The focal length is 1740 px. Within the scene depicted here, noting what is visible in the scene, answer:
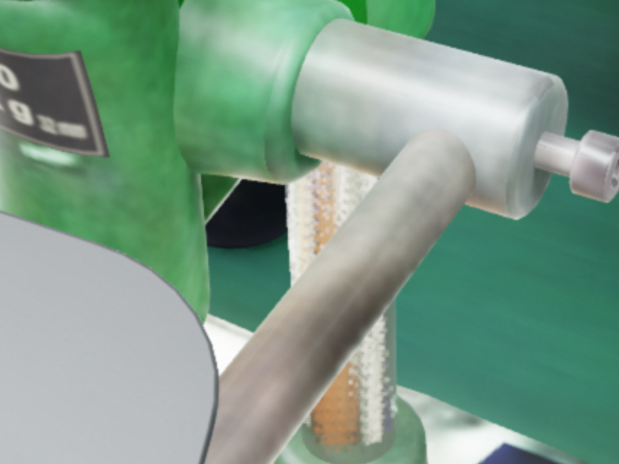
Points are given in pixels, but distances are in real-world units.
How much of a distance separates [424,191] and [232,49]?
0.05 metres

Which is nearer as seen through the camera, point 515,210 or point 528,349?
point 515,210

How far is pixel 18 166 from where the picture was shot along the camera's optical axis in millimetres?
325

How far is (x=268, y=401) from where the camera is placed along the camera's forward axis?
260mm

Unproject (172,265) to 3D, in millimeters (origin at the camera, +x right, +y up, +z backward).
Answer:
(-27, -7, -341)

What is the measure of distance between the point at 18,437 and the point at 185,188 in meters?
0.23

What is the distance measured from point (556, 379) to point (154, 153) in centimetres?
33.9

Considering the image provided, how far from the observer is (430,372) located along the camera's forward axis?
0.64 metres

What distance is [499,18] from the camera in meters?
0.81

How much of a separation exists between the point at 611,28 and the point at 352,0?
16.78 inches

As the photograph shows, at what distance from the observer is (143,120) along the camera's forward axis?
31.8 centimetres

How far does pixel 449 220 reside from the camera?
30.2 cm

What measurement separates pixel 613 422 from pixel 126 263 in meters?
0.52

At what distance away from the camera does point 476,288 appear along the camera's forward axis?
671mm

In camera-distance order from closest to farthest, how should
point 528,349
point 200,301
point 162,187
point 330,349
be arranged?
point 330,349
point 162,187
point 200,301
point 528,349

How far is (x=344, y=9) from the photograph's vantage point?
1.093 feet

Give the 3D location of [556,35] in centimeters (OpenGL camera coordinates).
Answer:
(11.2, 9.0, -79.4)

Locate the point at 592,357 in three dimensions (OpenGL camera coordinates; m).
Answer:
(0.104, -0.046, -0.641)

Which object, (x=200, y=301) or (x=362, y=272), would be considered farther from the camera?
(x=200, y=301)

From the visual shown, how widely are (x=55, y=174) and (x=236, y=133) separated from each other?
0.03 meters

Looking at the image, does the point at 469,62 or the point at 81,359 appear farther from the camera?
the point at 469,62

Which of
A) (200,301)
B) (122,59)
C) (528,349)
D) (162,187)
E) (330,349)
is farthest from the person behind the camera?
(528,349)

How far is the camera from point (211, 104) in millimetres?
322
